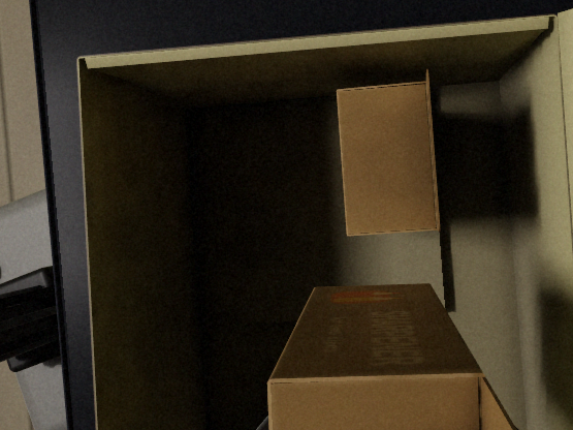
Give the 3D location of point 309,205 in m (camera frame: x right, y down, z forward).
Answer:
(0.012, -0.005, 0.285)

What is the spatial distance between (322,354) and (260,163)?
7.70 inches

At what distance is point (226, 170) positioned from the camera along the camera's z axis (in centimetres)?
29.4

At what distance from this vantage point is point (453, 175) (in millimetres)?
275

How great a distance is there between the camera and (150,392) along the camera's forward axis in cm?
24.2

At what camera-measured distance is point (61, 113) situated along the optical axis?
313mm

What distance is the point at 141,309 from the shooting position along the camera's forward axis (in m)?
0.24

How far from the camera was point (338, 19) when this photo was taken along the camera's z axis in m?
0.29

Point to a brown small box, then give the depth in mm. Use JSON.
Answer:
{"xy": [371, 423], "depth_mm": 89}

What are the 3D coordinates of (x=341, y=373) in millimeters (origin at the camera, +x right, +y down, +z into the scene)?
(8, 23, 90)

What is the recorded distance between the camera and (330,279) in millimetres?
283

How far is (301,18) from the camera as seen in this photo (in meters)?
0.29
